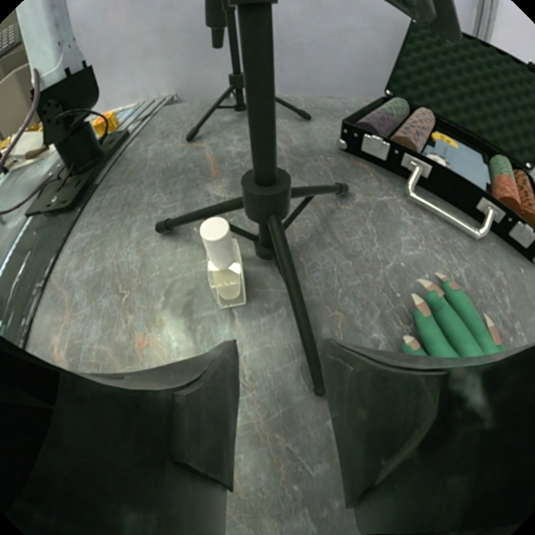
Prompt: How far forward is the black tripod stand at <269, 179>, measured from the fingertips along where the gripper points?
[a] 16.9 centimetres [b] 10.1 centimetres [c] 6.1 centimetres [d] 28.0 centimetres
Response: c

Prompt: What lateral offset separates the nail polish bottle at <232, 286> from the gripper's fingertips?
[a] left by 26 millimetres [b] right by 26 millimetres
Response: a

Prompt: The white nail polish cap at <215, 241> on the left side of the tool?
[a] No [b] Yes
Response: b

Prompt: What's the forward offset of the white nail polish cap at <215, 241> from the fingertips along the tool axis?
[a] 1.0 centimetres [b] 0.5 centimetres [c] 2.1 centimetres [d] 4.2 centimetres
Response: d

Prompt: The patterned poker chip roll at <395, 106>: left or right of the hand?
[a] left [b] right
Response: b

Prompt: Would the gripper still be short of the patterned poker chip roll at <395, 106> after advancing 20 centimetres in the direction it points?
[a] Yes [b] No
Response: a

